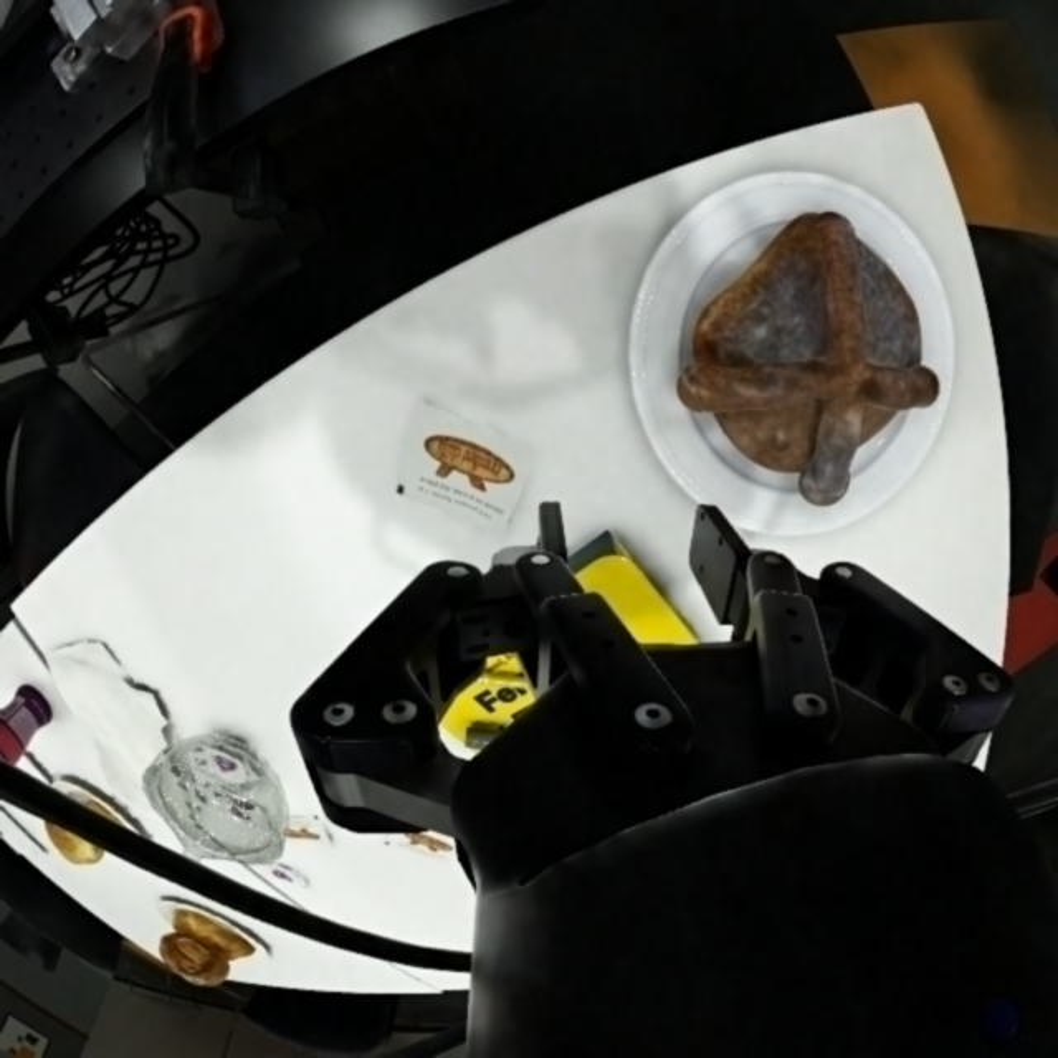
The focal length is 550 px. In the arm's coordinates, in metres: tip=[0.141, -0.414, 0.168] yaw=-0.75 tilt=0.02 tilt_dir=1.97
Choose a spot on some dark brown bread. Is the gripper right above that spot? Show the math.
Dark brown bread: at (830, 371)
Spot straight below the gripper: (596, 441)
Gap right in the picture ≈ 0.094 m
Gap up in the picture ≈ 0.050 m
Picture right, in the arm's axes = (cos(yaw), sin(yaw)) = (cos(-0.75), sin(-0.75)) = (0.732, -0.682)
Picture up, in the arm's axes = (-sin(yaw), cos(yaw)) = (0.682, 0.732)
Move = gap right × picture right + gap up × picture up = 0.094 × (0.732, -0.682) + 0.050 × (0.682, 0.732) = (0.103, -0.028) m
New position = tip + move = (0.141, -0.414) + (0.103, -0.028) = (0.244, -0.442) m
Length of the move = √(0.103² + (-0.028)²) = 0.107 m
Lined up (within 0.02 m)? 0.107 ≥ 0.02, so no
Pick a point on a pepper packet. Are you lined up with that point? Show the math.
Pepper packet: at (493, 483)
Spot straight below the gripper: (596, 441)
Gap right in the picture ≈ -0.051 m
Gap up in the picture ≈ -0.023 m
Picture right, in the arm's axes = (cos(yaw), sin(yaw)) = (cos(-0.75), sin(-0.75)) = (0.732, -0.682)
Picture up, in the arm's axes = (-sin(yaw), cos(yaw)) = (0.682, 0.732)
Move = gap right × picture right + gap up × picture up = -0.051 × (0.732, -0.682) + (-0.023) × (0.682, 0.732) = (-0.053, 0.018) m
New position = tip + move = (0.141, -0.414) + (-0.053, 0.018) = (0.088, -0.396) m
Length of the move = √((-0.053)² + 0.018²) = 0.056 m
Lined up (within 0.02 m)? 0.056 ≥ 0.02, so no
